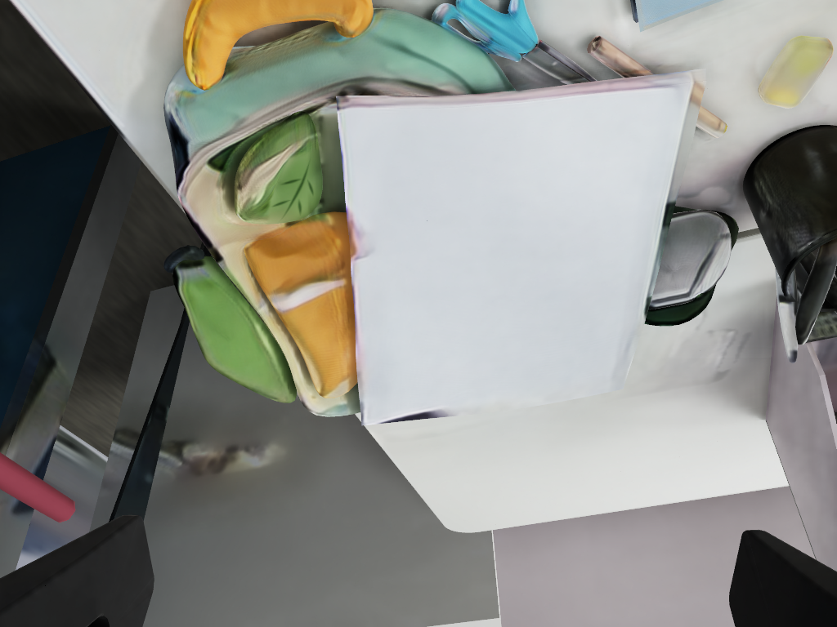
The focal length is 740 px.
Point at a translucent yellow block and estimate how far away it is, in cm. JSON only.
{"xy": [800, 51], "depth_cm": 43.2}
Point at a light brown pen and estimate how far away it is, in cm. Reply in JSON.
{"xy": [615, 55], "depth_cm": 43.2}
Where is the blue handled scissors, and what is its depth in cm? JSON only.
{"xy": [487, 27], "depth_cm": 41.8}
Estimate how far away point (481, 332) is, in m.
0.540
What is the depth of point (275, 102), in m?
0.421
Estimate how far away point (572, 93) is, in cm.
42.4
